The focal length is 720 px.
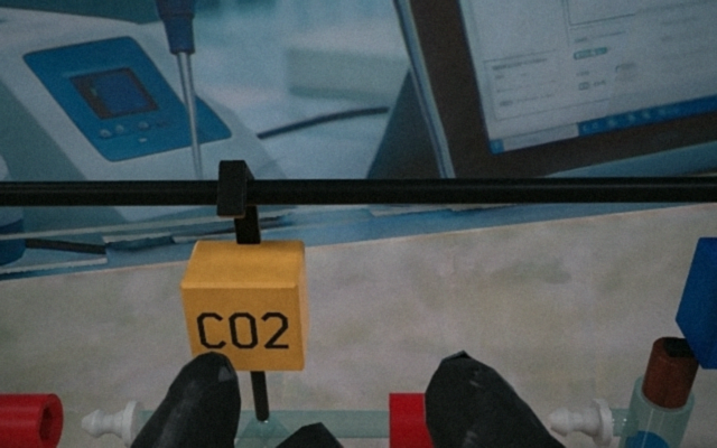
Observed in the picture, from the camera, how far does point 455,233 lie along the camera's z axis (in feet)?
1.800

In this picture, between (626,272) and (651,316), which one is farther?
(626,272)

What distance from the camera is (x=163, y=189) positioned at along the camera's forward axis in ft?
0.535

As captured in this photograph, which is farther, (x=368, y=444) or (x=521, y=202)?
(x=368, y=444)

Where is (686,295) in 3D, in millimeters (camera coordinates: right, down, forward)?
(86, 19, 188)

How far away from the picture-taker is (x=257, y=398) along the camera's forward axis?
197 mm

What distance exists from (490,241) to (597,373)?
0.148 meters

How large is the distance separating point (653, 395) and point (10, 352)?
386 millimetres

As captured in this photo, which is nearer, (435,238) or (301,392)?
(301,392)

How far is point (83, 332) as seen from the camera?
457 millimetres

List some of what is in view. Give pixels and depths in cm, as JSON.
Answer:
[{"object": "laboratory apparatus", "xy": [444, 187], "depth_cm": 16.2}]

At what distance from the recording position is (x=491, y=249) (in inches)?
20.85

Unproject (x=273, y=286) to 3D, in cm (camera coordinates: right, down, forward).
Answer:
(-2.0, 1.5, 16.7)

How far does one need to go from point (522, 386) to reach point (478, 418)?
29.0cm

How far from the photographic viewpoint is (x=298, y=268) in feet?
0.568

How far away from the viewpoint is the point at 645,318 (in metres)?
0.459

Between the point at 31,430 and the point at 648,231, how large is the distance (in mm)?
471

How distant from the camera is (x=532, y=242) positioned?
53.6 centimetres
